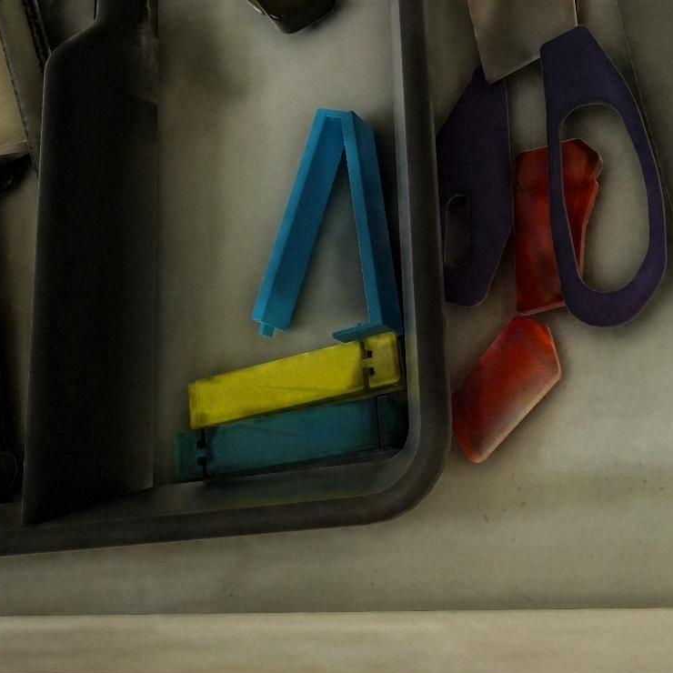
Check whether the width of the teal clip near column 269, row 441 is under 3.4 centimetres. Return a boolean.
True
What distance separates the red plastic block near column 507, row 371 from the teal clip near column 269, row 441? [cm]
6.5
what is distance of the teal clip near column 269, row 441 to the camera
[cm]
24.7
